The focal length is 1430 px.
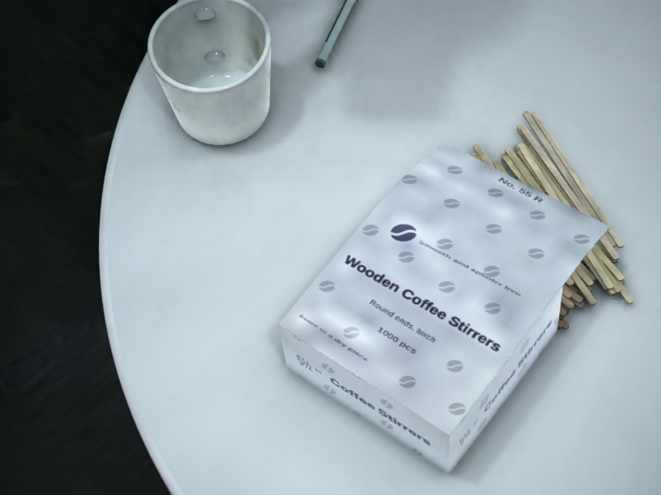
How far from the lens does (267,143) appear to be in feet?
3.779

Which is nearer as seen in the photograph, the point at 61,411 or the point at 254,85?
the point at 254,85

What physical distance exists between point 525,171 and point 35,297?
39.82 inches

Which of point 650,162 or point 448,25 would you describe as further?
point 448,25

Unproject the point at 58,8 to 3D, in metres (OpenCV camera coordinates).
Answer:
(-0.417, -0.366, 2.200)

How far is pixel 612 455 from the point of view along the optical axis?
3.277ft

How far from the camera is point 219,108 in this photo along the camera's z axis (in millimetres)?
1094

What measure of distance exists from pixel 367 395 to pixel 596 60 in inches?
14.69

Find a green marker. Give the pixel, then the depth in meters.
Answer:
[323, 55], 1.181 meters

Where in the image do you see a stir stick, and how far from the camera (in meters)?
(538, 122), 1.143 meters

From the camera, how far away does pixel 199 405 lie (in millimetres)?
1038

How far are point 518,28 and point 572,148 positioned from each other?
0.128 meters

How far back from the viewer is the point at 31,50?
85.15 inches

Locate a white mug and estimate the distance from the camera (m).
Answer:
(189,45), 1.147 m

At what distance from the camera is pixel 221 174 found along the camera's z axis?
1.139 meters

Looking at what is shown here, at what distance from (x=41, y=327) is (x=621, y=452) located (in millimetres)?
1098

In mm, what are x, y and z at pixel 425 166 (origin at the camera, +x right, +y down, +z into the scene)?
(70, -60, 1056)

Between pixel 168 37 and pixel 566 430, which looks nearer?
pixel 566 430

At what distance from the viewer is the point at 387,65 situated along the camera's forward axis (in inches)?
46.62

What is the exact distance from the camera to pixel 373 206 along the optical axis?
1115 mm
